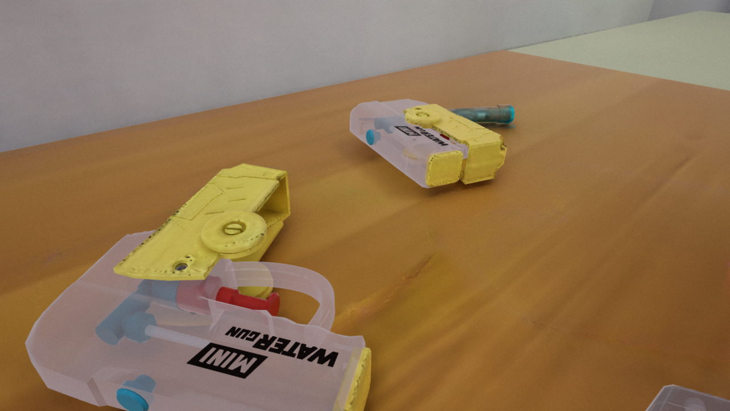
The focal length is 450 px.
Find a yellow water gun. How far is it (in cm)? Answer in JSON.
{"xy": [402, 136], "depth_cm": 24.3}
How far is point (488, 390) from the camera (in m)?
0.132
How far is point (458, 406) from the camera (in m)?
0.127
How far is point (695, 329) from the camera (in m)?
0.157
